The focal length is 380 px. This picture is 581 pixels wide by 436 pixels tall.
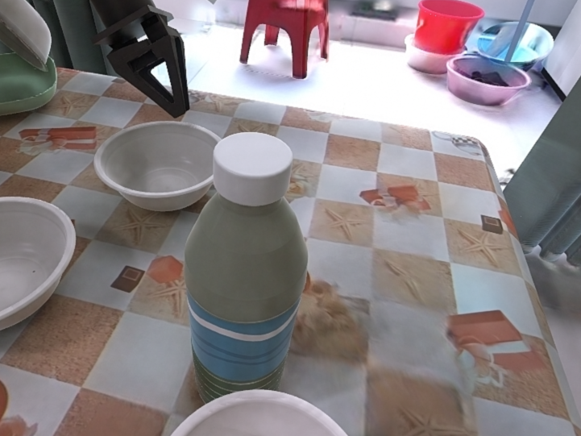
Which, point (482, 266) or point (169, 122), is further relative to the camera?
point (169, 122)

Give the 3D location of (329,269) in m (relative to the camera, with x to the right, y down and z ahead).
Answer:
(0.036, 0.048, 0.363)

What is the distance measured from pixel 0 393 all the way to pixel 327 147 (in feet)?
1.364

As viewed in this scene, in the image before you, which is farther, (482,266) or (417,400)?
(482,266)

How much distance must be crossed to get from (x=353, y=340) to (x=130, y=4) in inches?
14.70

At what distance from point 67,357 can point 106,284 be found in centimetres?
6.7

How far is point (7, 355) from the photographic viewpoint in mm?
262

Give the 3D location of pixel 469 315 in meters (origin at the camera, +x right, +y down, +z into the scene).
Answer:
(0.148, 0.082, 0.337)

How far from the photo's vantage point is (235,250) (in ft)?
0.494

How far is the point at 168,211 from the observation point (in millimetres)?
392

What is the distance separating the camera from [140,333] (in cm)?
29.0

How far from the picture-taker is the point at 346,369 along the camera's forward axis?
0.956 ft

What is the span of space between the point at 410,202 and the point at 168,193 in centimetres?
26.1

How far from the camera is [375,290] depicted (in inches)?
13.71

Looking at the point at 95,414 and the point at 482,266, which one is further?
the point at 482,266

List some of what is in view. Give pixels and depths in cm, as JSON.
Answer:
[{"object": "white bowl", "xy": [10, 28], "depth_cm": 42.4}]

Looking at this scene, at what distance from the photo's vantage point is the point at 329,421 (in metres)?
0.150

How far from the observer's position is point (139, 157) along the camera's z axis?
427 mm
